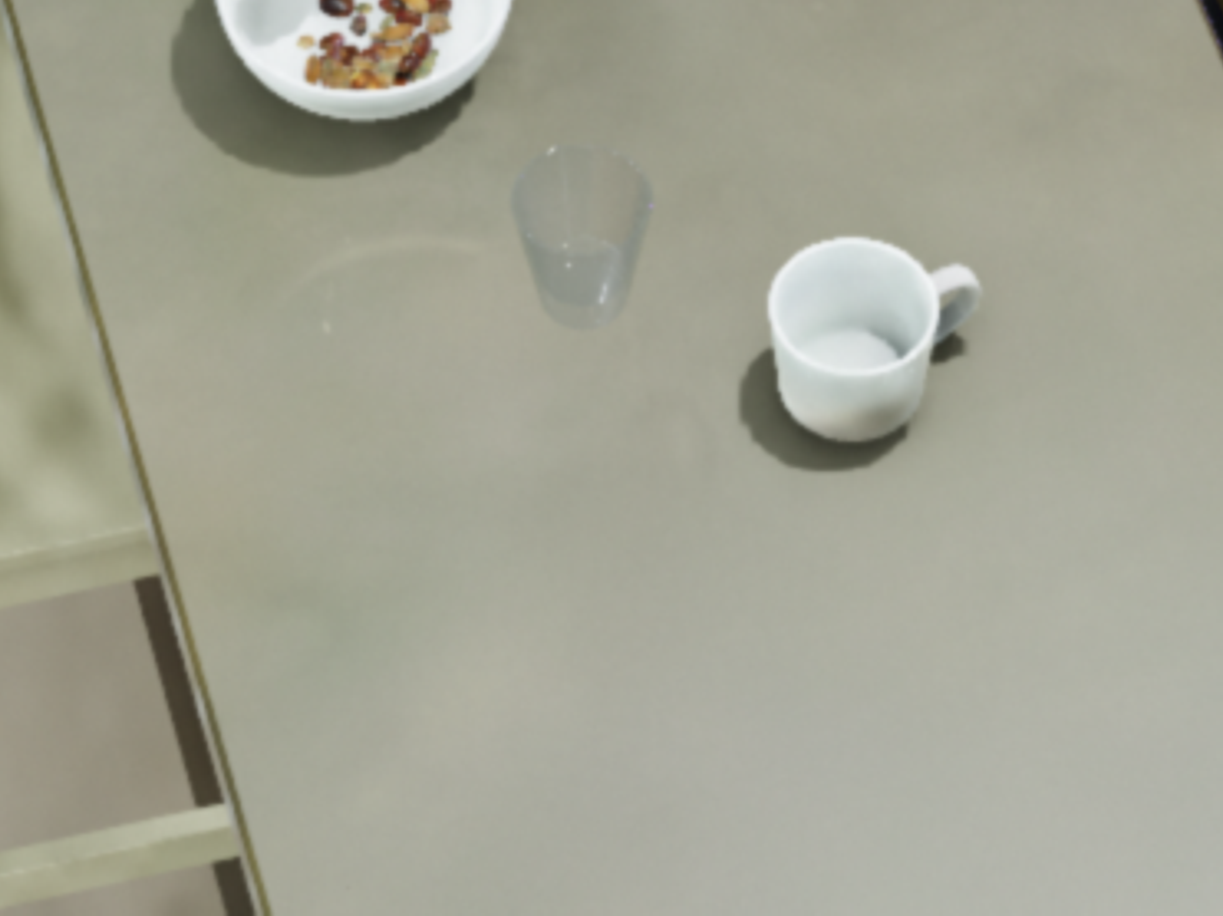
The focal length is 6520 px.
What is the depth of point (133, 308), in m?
3.524
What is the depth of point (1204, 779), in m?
3.320
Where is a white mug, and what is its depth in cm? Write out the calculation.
Position in the image: (852, 341)
Edges: (799, 421), (901, 250)
Apparent span = √((901 − 799)² + (421 − 250)²) = 199 px
Real span ≈ 10.5 cm
Distance from the camera = focal length × real span / apparent span = 6520 × 10.5 / 199 = 344.0 cm
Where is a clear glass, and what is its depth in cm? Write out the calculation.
Position in the image: (585, 278)
Edges: (581, 144), (581, 328)
Apparent span = 328 − 144 = 184 px
Real span ≈ 10.0 cm
Distance from the camera = focal length × real span / apparent span = 6520 × 10.0 / 184 = 354.3 cm
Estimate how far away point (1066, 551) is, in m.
3.409
